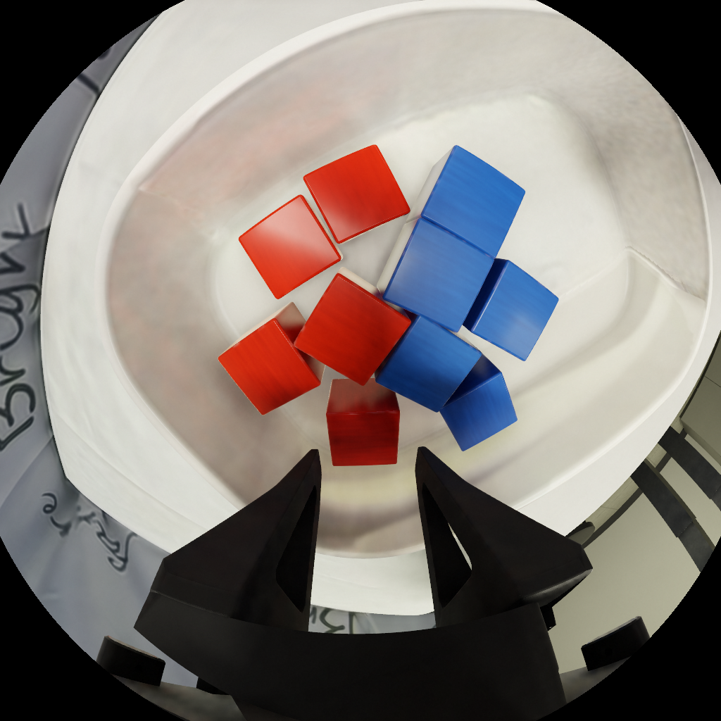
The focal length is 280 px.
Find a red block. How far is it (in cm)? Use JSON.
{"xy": [350, 349], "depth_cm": 10.0}
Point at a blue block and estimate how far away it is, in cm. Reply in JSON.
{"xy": [462, 196], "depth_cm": 7.8}
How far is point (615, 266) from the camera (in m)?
0.112
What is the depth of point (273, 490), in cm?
6.9
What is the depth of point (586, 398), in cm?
10.9
